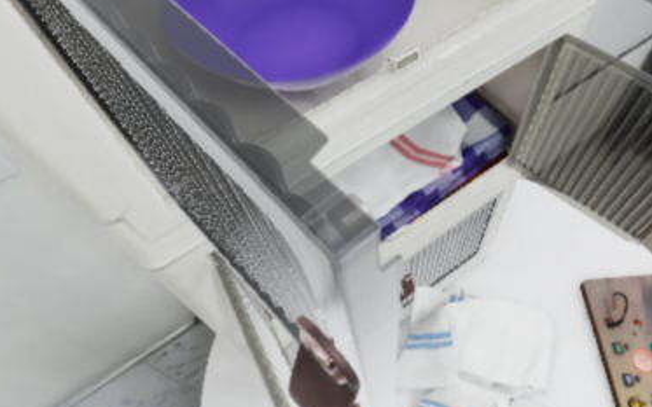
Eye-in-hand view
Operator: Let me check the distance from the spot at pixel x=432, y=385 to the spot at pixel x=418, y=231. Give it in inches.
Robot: 11.9 inches
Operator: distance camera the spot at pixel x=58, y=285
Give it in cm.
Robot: 75.6 centimeters
